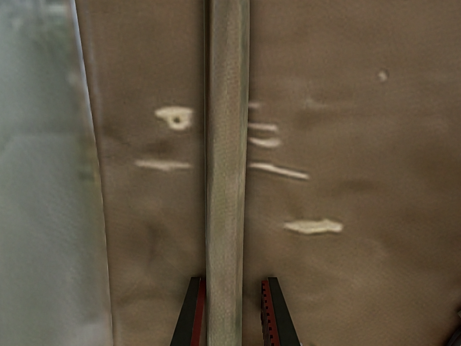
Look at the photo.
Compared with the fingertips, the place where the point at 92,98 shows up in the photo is higher.
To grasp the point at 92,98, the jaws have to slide left.
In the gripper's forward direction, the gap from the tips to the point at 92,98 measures 1.1 cm.
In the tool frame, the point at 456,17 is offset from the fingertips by 9.5 cm to the right, 12.9 cm up and 1.8 cm forward.
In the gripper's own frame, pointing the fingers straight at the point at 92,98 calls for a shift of 6.2 cm to the left and 9.5 cm up.
